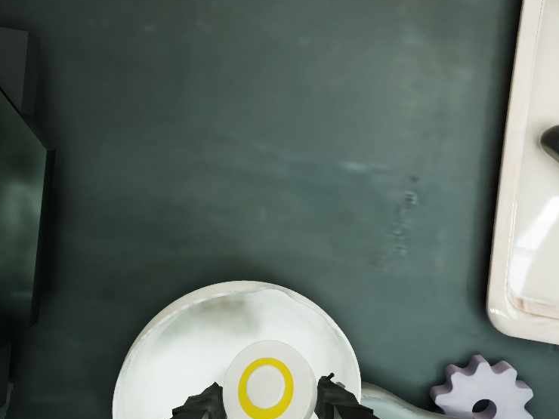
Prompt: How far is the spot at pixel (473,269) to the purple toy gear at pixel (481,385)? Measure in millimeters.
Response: They're about 61 mm apart.

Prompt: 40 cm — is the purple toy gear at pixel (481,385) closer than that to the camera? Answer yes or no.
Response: Yes

